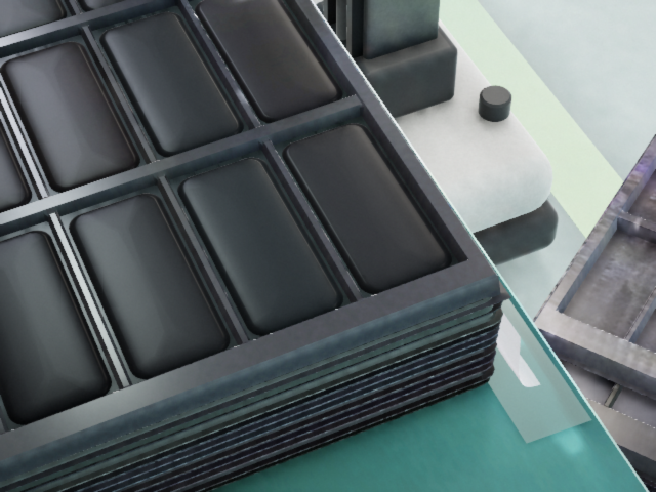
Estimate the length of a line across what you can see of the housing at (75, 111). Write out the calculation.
True size ≈ 5.2 cm
Edges: (26, 133), (109, 97)
Apparent size = √((109 - 26)² + (133 - 97)²) = 90 px
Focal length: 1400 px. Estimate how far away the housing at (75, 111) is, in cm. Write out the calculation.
Depth = focal length · true size / apparent size = 1400 · 5.2 / 90 = 80.9 cm
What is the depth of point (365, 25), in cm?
164.4
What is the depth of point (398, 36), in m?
1.675
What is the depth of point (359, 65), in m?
1.680
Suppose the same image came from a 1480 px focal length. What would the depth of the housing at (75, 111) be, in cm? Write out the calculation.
Depth = focal length · true size / apparent size = 1480 · 5.2 / 90 = 85.5 cm
